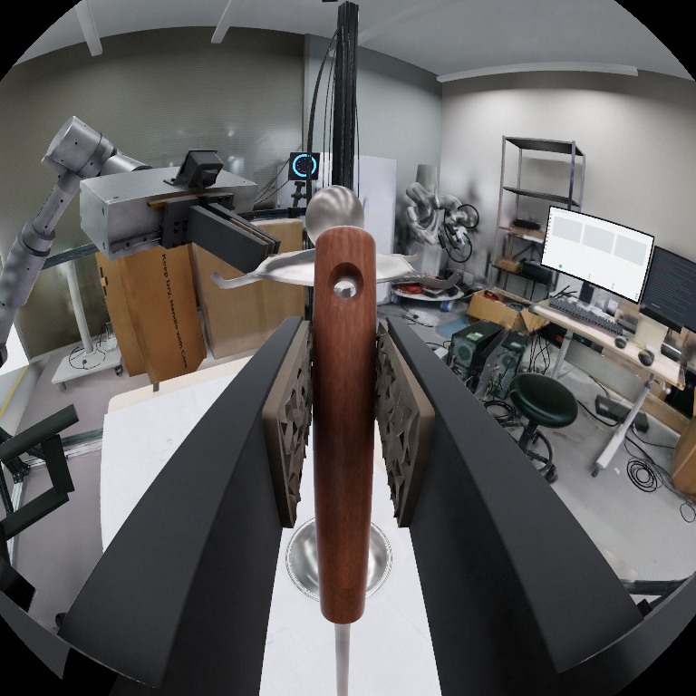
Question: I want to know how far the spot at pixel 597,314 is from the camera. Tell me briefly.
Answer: Roughly 1.205 m.

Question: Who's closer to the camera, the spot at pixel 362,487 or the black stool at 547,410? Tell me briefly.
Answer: The spot at pixel 362,487, I think.

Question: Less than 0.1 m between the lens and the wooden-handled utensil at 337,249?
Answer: yes

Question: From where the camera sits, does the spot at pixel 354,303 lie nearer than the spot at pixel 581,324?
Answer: yes

